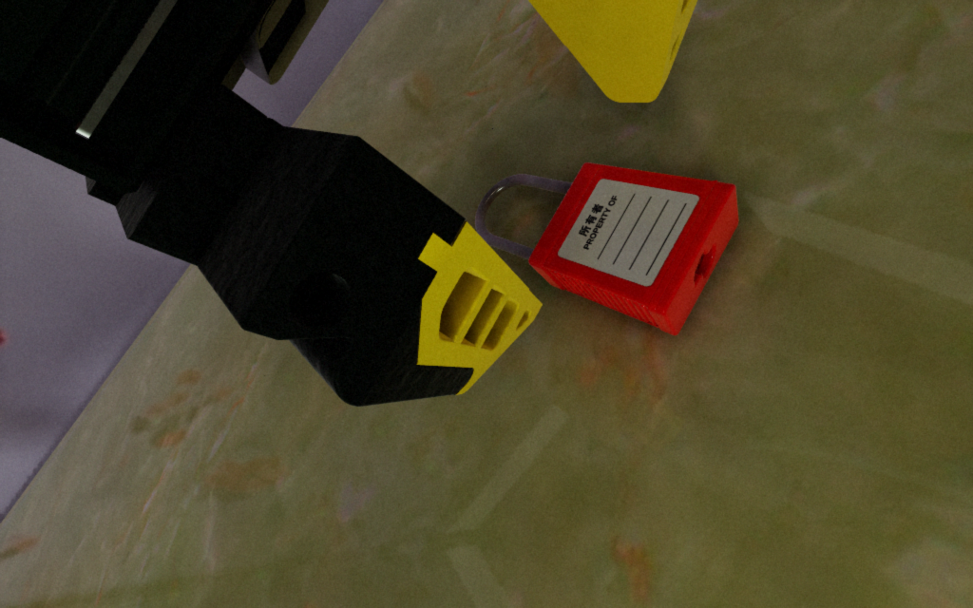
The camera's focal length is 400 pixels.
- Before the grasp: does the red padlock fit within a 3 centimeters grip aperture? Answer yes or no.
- No
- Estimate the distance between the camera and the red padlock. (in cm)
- Around 11.2 centimeters
